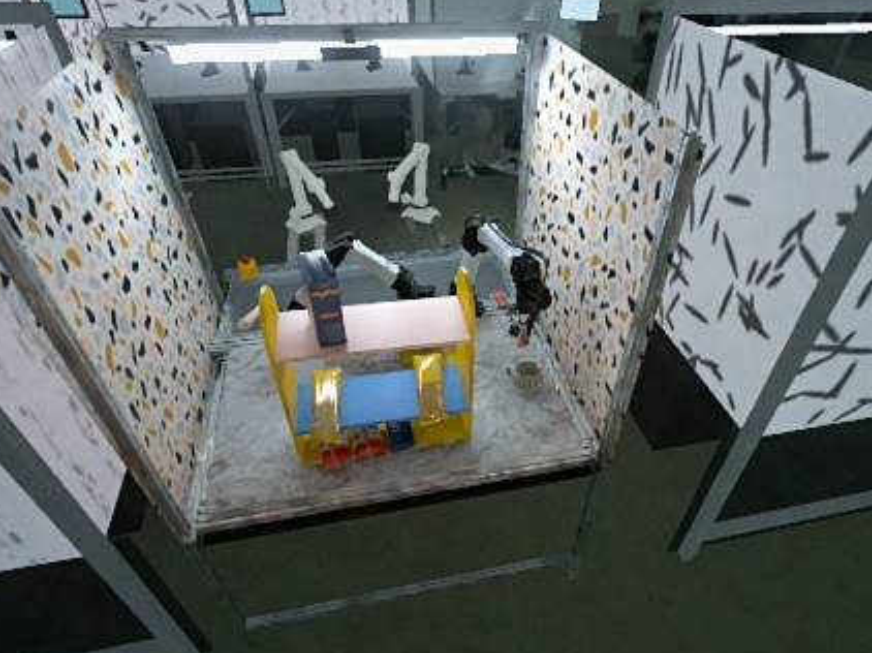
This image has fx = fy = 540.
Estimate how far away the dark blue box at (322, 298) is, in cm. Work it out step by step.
True span ≈ 23.4 cm
Edges: (313, 252), (333, 347)
Span in the image = sqrt((333 - 313)^2 + (347 - 252)^2) = 97 px
Depth = focal length * true span / span in the image = 540 * 23.4 / 97 = 130.3 cm
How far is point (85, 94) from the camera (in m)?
1.388
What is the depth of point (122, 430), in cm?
116.7
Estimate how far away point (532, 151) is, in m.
2.038
